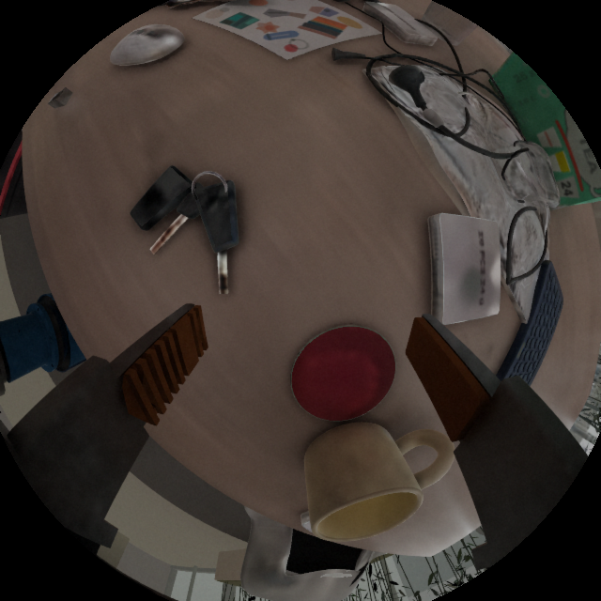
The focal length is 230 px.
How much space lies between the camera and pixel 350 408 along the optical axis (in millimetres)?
181

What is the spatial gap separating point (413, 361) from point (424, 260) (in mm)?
136

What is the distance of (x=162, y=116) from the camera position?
0.440 ft

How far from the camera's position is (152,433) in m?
0.179

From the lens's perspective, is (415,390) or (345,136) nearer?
(345,136)

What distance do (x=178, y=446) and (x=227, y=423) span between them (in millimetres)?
77

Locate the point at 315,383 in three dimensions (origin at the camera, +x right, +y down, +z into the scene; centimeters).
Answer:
(1.2, 6.7, 17.5)

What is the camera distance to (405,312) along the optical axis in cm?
17.4

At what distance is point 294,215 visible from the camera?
158 mm

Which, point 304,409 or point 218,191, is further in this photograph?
point 304,409

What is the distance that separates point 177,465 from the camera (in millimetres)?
1039

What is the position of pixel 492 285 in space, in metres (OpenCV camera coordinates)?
(0.179, -0.014, 0.157)

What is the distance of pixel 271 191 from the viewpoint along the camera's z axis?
15.4 centimetres

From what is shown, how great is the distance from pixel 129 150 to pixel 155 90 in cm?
7.9

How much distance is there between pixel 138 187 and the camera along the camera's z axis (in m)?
0.144

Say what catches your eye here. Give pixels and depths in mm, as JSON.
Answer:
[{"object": "blue keyboard", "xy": [550, 301], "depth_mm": 176}, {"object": "cream mug", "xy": [360, 498], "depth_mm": 102}, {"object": "sticker sheet", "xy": [296, 44], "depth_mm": 125}, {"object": "red round coaster", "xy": [326, 368], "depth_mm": 173}, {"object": "small white square box", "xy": [471, 255], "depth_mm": 152}]

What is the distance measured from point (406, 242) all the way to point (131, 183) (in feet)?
0.802
